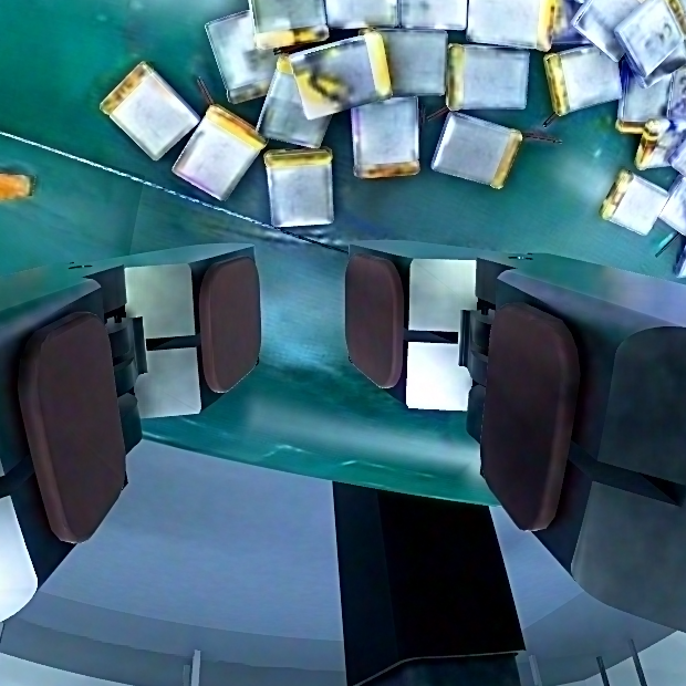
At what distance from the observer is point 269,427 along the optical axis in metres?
0.228

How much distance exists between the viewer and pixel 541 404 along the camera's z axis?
0.061 m

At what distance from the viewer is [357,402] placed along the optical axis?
22.1 cm

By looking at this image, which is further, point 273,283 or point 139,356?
point 273,283

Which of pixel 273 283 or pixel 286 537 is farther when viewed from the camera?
pixel 286 537

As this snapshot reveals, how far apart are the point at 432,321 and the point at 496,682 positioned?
0.450 m

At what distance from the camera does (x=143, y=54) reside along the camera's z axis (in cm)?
12.5

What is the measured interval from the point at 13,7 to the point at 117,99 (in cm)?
4.6

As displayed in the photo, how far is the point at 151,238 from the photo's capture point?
0.163 metres

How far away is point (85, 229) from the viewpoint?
0.520ft

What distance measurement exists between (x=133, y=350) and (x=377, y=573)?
45.2cm

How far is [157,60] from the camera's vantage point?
0.126 m

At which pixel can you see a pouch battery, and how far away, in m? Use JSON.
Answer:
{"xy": [300, 186], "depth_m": 0.152}

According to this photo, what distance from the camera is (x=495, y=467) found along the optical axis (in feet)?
0.247

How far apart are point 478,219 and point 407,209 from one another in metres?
0.025

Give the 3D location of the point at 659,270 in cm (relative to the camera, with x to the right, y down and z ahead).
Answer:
(13.2, -2.8, 18.9)

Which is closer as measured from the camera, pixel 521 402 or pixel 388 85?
pixel 521 402

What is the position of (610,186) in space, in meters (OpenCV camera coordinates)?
(0.096, -0.054, 0.163)
